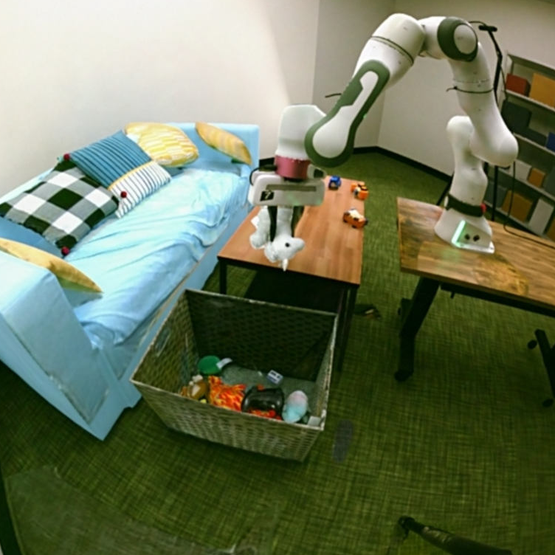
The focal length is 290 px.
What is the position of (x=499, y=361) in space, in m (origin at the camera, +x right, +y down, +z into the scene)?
(1.114, 0.418, 1.126)

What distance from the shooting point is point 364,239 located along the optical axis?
1914 mm

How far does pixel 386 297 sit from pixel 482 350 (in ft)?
1.951

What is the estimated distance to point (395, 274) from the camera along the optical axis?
5.351ft

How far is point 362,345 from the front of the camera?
122.1 cm

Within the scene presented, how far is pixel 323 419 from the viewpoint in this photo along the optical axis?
613 mm

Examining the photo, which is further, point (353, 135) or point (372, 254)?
point (372, 254)

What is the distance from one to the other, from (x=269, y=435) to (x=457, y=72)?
1.052 metres

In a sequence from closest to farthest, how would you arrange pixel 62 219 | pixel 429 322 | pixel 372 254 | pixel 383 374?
pixel 62 219 < pixel 383 374 < pixel 429 322 < pixel 372 254

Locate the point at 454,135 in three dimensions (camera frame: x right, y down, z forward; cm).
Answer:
(52.4, -42.1, 68.0)

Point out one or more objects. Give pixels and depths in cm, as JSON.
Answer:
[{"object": "mustard pillow", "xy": [206, 132], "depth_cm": 155.3}, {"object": "green plush toy", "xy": [204, 364], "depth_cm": 104.8}, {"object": "striped pillow", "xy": [111, 162], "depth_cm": 114.9}]

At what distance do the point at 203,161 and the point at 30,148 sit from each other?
1.213 m

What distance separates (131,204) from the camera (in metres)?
1.180

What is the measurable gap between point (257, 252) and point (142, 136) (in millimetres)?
1290

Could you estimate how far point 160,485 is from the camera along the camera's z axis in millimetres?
720

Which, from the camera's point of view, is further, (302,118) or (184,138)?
(184,138)

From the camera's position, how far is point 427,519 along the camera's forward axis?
2.065ft

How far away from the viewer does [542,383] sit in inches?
38.99
